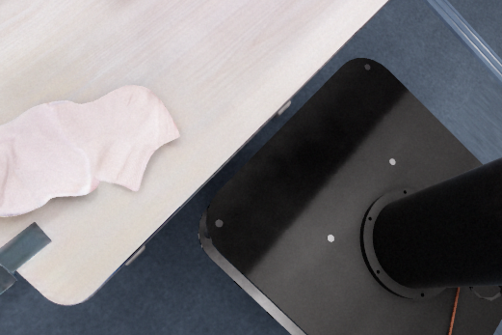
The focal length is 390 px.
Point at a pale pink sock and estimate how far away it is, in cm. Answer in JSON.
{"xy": [3, 155], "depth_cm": 31.6}
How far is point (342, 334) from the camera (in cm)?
62.5
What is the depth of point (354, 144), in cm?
70.2
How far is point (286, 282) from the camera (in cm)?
61.9
